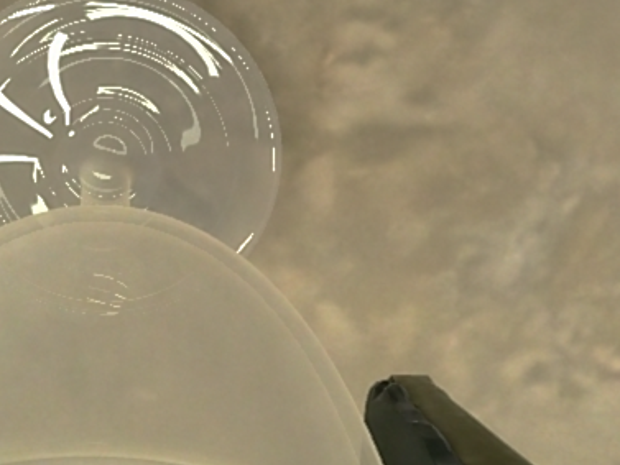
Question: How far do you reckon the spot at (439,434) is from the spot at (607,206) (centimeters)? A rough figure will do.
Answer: 21cm.

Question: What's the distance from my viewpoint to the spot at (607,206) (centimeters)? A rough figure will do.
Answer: 33cm.

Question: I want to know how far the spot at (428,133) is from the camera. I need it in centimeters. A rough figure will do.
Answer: 32cm.

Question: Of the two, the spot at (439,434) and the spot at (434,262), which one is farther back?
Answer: The spot at (434,262).

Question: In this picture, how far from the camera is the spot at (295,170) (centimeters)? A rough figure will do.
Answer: 32cm.

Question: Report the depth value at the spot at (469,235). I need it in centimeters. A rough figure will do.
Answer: 32cm.

